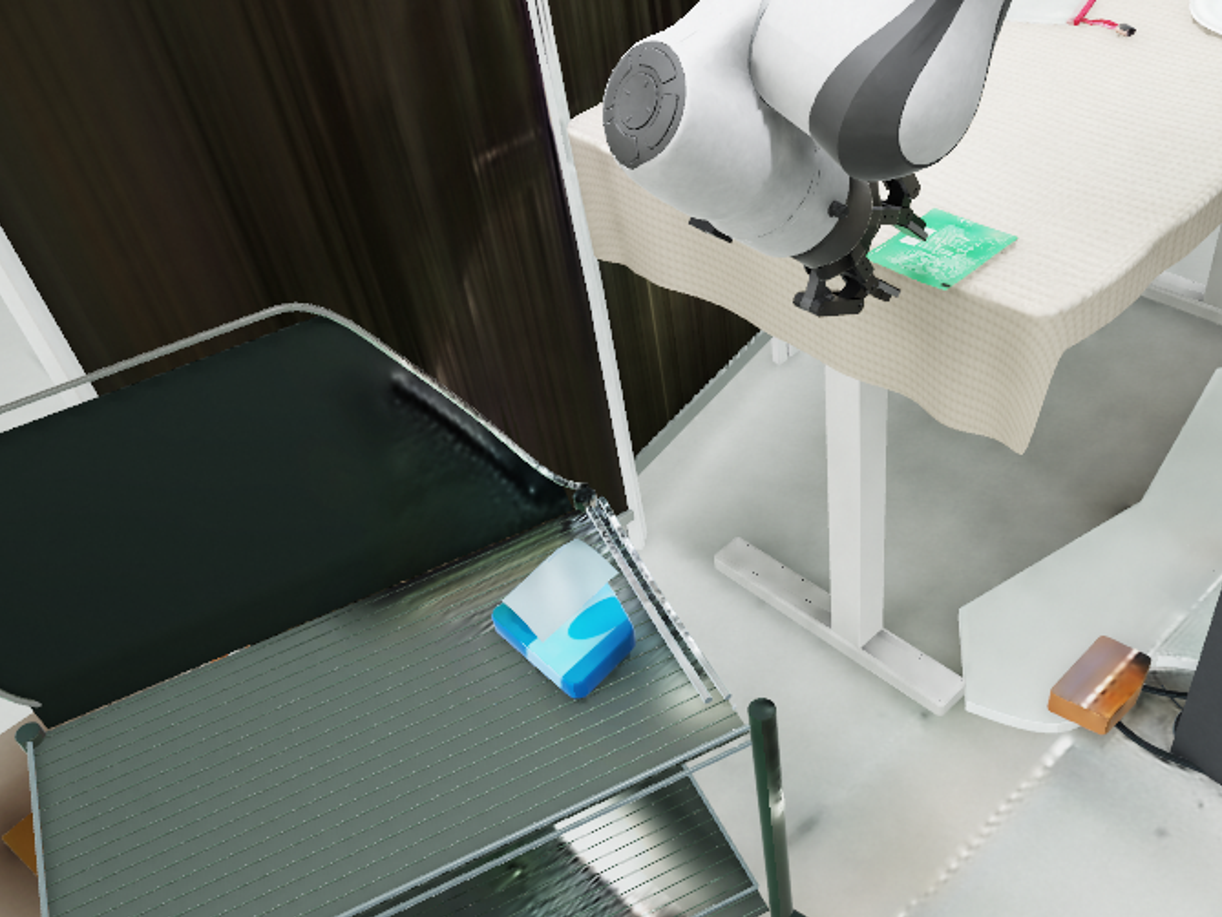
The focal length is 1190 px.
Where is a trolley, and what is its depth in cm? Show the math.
Pixel: (548, 824)
Edge pixels: (36, 851), (682, 626)
Size in pixels = √((682 - 36)² + (851 - 626)²) = 684 px
True size ≈ 61.1 cm
Depth = focal length · true size / size in pixels = 1190 · 61.1 / 684 = 106.3 cm
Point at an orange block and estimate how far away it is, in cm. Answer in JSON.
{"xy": [1115, 684], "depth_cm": 146.5}
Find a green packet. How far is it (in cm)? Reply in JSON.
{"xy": [941, 267], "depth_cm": 96.9}
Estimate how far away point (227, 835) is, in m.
1.036
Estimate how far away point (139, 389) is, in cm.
111.6
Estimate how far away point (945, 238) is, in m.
0.995
